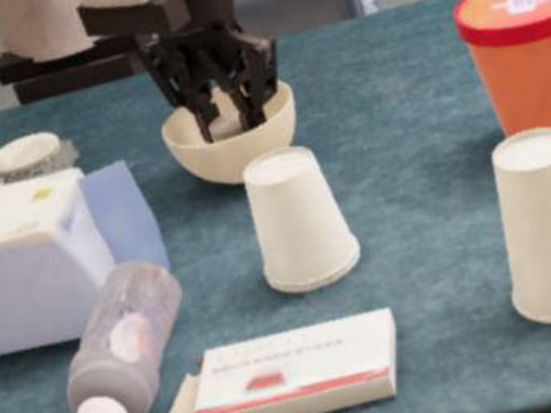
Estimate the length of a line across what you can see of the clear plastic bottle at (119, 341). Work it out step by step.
True span ~ 5.5 cm
Edges: (84, 332), (162, 352)
Span in the image = sqrt((162 - 84)**2 + (352 - 332)**2) = 81 px
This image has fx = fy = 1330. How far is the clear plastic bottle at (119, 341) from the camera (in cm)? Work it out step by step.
Depth = focal length * true span / span in the image = 1330 * 5.5 / 81 = 90.3 cm
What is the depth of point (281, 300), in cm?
99.5
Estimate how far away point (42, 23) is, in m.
1.516
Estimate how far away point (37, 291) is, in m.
0.991
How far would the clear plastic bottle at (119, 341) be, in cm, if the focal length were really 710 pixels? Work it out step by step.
Depth = focal length * true span / span in the image = 710 * 5.5 / 81 = 48.2 cm
